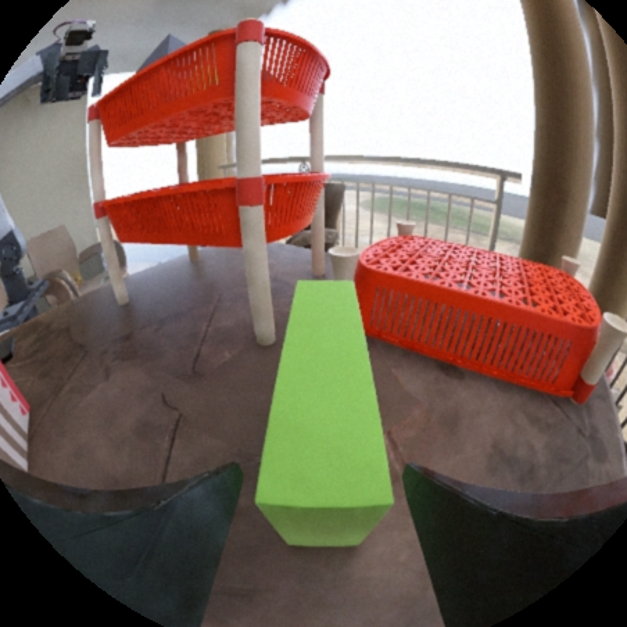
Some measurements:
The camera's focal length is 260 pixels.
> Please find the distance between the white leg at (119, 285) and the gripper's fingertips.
The white leg at (119, 285) lies roughly 0.387 m from the fingertips.
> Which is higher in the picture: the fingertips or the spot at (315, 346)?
The spot at (315, 346) is higher in the picture.
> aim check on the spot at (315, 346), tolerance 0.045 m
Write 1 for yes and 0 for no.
1
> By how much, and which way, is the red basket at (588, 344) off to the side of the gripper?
Taken left-right from the claw, the red basket at (588, 344) is located 0.232 m to the right.
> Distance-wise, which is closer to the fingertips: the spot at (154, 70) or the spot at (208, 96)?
If you compare the spot at (154, 70) and the spot at (208, 96), the one nearest the gripper jaws is the spot at (208, 96).
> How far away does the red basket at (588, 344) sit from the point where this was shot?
Looking through the camera, the red basket at (588, 344) is about 0.144 m away.
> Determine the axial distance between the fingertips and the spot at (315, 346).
Ignoring sideways offset, the spot at (315, 346) is ahead of the fingertips along the gripper's pointing direction by 0.039 m.
